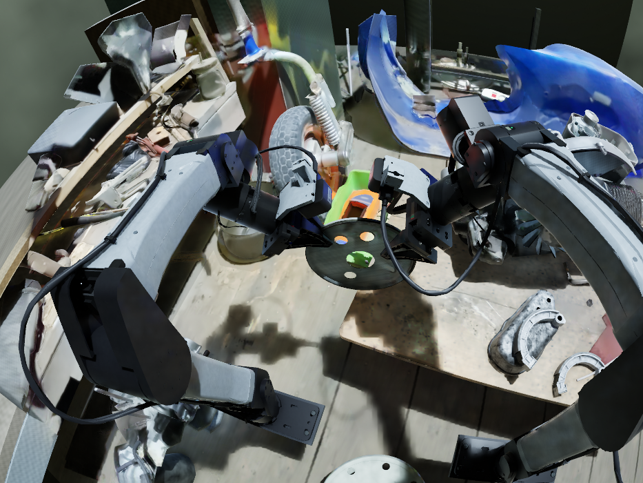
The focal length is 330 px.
Depth estimate for the scooter wheel near column 307, row 122, please. 90.5 centimetres
Depth estimate for the spot at column 90, row 52, please. 106.0 centimetres
Depth estimate for the spot at column 495, row 207, please. 29.3 centimetres
Depth estimate for the round plate near column 335, row 260, please. 55.3 centimetres
Depth estimate for the grey sheet-metal scrap near column 136, row 50, please. 54.5 centimetres
